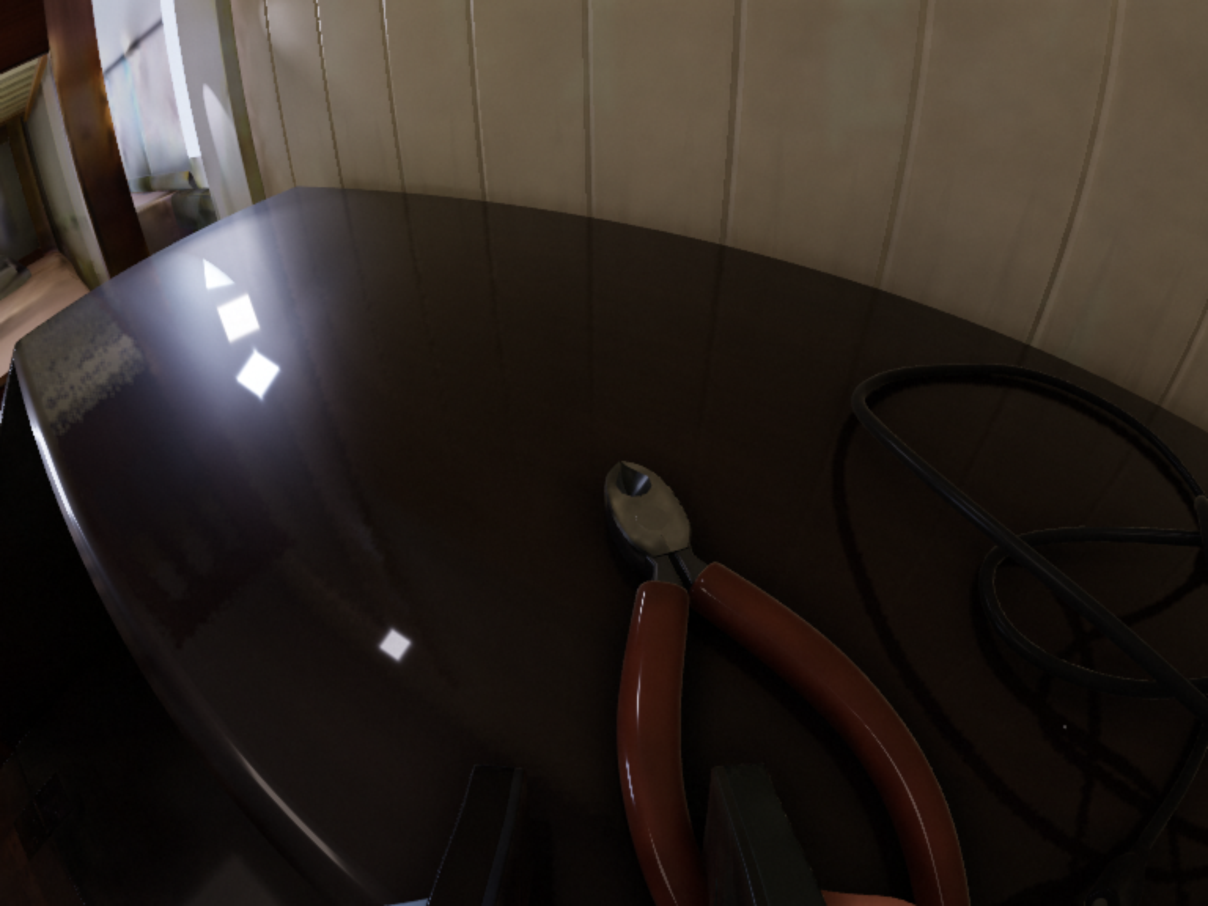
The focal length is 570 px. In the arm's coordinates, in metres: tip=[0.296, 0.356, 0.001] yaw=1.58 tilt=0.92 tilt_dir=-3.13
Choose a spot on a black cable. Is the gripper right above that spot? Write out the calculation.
Black cable: pixel (1016, 545)
Going straight down, the gripper lands at: (619, 831)
Error right in the image ≈ 0.073 m
Error up in the image ≈ 0.034 m
Image right, in the arm's axes = (cos(yaw), sin(yaw)) = (cos(1.58), sin(1.58)) = (-0.009, 1.000)
Image up, in the arm's axes = (-sin(yaw), cos(yaw)) = (-1.000, -0.009)
Move = error right · image right + error up · image up = 0.073 · (-0.009, 1.000) + 0.034 · (-1.000, -0.009) = (-0.035, 0.073) m
Target = tip + move = (0.296, 0.356) + (-0.035, 0.073) = (0.261, 0.429) m
Distance to move = √((-0.035)² + 0.073²) = 0.081 m
Lined up (within 0.02 m)? 0.081 ≥ 0.02, so no
